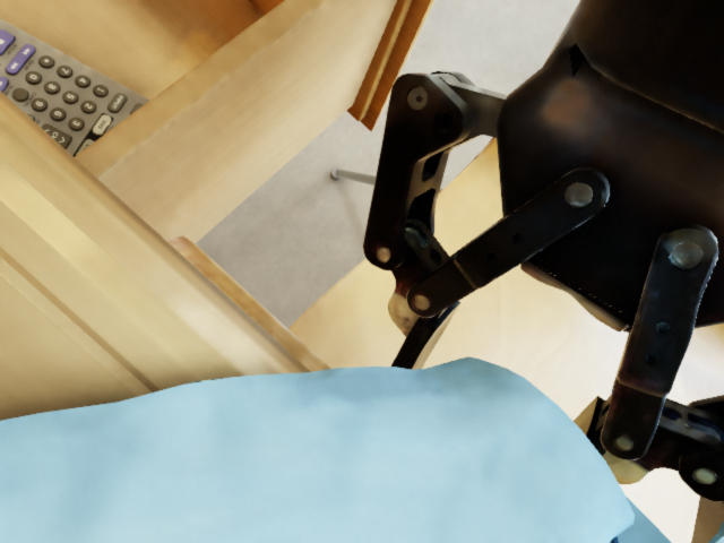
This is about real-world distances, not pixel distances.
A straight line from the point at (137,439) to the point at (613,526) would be 8.0 centimeters long.
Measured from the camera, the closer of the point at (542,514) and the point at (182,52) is the point at (542,514).
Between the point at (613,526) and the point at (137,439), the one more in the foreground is the point at (137,439).
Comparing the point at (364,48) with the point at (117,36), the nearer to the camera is the point at (364,48).
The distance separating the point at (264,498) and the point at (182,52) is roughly 27.8 centimeters.
